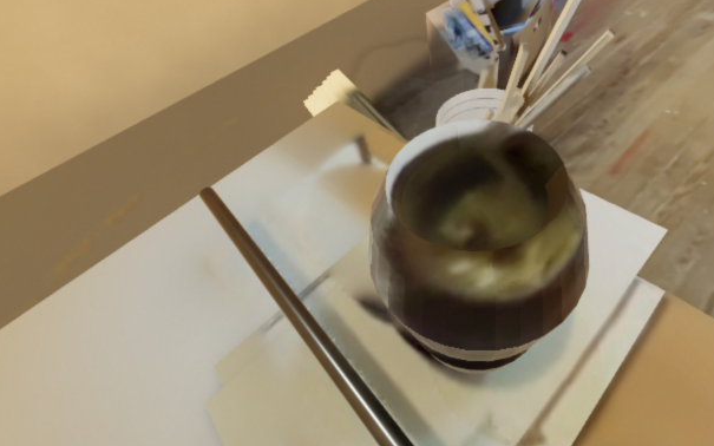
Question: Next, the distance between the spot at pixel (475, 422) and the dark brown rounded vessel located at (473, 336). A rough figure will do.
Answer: 9 centimetres

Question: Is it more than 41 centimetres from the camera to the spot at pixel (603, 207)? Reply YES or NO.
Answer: NO

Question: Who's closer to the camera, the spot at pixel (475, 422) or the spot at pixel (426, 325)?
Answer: the spot at pixel (426, 325)

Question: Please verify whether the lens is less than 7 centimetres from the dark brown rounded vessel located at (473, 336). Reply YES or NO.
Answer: NO

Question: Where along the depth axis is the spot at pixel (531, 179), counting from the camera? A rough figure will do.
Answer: 12 centimetres

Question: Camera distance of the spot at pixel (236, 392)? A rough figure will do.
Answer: 22 centimetres

